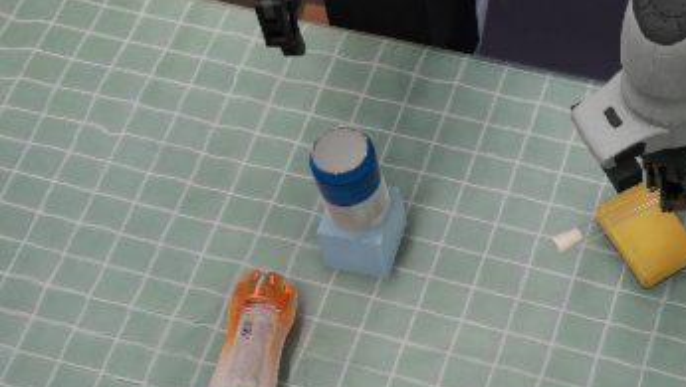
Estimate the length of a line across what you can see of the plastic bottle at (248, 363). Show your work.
True span ≈ 5.7 cm
Edge pixels: (220, 357), (277, 371)
Apparent span = √((277 - 220)² + (371 - 357)²) = 59 px
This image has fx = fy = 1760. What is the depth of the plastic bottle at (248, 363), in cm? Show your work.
Depth = focal length × true span / apparent span = 1760 × 5.7 / 59 = 170.0 cm
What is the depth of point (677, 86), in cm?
151.2
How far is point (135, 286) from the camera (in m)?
1.823
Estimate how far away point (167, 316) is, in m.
1.800
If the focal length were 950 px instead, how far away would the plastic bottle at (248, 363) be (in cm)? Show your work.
Depth = focal length × true span / apparent span = 950 × 5.7 / 59 = 91.8 cm
